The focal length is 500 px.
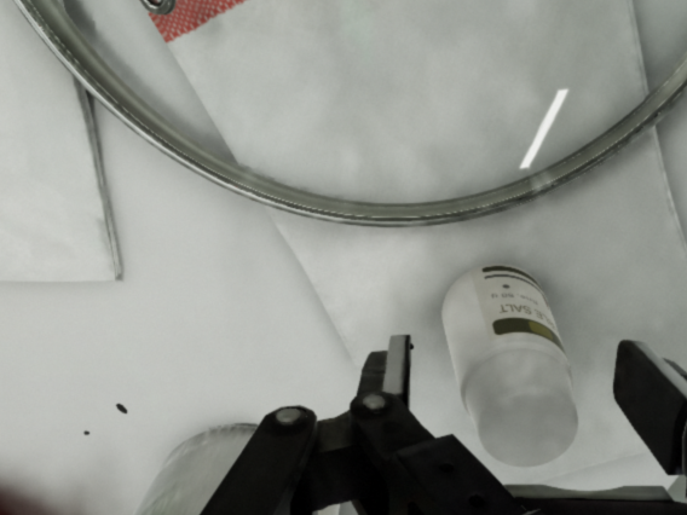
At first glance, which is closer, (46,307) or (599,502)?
(599,502)

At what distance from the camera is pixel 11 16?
0.174 m

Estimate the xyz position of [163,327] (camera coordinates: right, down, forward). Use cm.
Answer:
(-7.4, 2.9, 23.0)

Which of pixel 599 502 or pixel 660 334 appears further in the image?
pixel 660 334

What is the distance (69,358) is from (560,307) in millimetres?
215

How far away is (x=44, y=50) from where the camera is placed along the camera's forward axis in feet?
0.587

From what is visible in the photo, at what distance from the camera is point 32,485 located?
0.282 m

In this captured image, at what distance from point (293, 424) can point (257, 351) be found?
124 mm

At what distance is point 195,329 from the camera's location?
229 mm

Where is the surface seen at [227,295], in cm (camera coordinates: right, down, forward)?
(-4.6, 1.6, 21.9)

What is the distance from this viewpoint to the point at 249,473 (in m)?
0.095

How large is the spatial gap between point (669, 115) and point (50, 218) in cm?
23.7

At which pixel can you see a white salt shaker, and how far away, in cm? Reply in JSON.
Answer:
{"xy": [518, 319], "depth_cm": 15.4}

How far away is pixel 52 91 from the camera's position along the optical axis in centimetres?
18.6

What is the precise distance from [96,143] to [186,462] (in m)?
0.138

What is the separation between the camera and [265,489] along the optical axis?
0.297 feet

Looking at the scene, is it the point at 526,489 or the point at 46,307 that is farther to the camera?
the point at 46,307

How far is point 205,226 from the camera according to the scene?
8.16 inches
